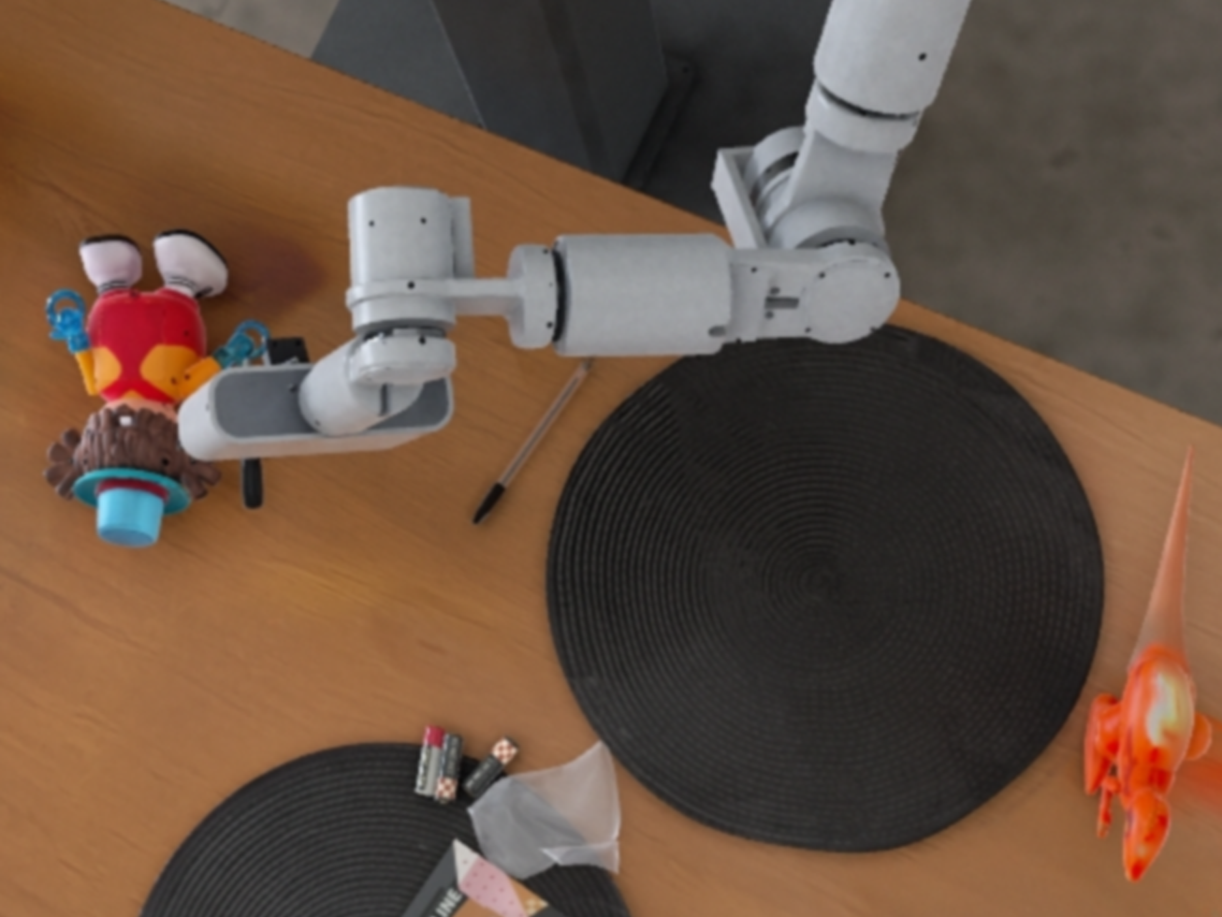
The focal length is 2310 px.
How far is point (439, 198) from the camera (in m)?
1.332
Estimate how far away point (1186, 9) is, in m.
2.504
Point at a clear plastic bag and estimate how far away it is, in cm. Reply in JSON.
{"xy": [516, 827], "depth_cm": 167.2}
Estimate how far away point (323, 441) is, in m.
1.482
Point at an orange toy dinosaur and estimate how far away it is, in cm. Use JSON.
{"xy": [1165, 733], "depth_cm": 149.9}
